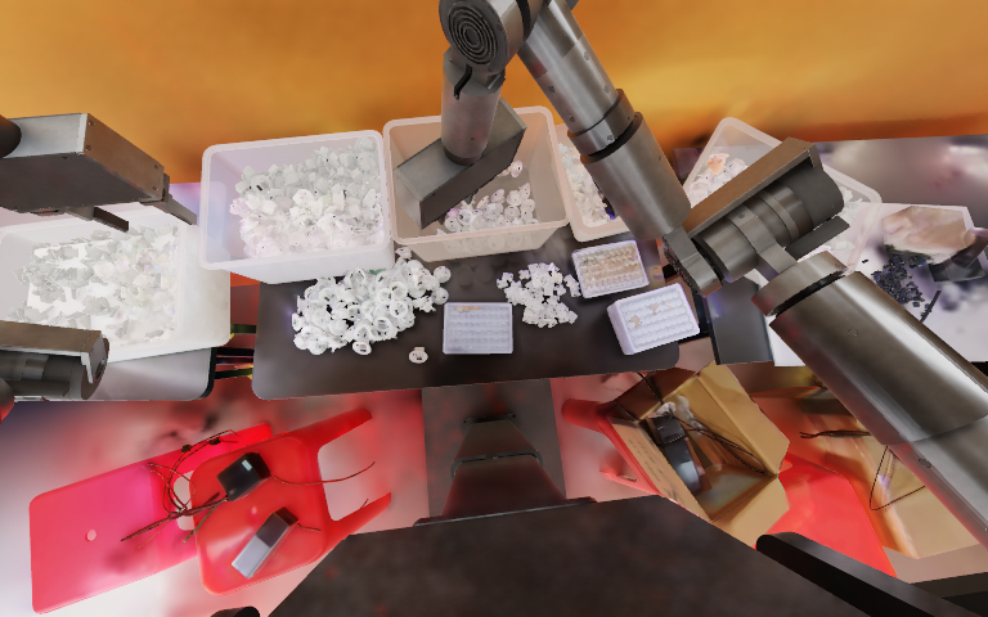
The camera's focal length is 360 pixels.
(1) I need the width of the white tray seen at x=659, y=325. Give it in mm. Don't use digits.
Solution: One hundred thirty millimetres.
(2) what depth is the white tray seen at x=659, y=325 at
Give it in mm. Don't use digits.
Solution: Six hundred thirty-nine millimetres.
